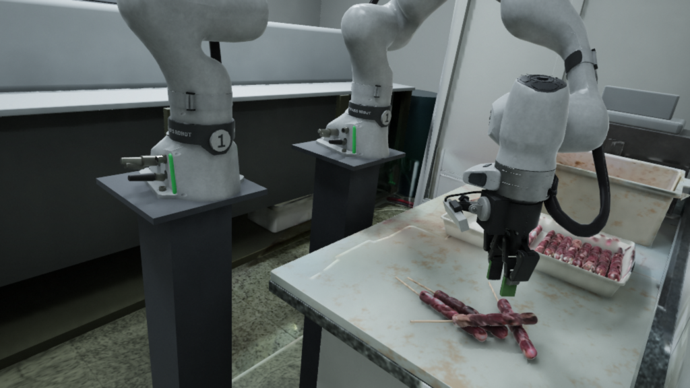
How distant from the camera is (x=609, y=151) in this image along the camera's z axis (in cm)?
144.2

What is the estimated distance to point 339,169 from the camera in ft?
3.862

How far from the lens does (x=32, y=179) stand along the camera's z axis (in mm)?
1523

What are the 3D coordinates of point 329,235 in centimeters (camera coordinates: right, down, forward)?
(-4.8, 12.5, 126.4)

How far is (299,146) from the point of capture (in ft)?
3.928

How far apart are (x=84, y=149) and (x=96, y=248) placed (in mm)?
434

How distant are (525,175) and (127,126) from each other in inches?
63.66

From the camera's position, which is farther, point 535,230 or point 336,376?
point 535,230

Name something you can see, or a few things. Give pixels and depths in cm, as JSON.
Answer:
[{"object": "meat skewer", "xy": [521, 318], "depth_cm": 71.6}]

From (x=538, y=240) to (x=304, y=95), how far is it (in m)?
1.605

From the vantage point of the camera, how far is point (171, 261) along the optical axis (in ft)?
2.638

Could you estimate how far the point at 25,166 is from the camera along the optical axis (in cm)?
149.4

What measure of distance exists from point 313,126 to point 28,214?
4.851 ft

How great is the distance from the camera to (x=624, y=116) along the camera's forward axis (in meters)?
1.420

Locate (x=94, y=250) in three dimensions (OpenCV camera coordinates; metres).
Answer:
(-1.060, 0.238, 1.772)

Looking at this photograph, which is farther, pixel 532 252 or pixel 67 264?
pixel 67 264

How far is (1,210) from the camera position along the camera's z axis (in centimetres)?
147.9
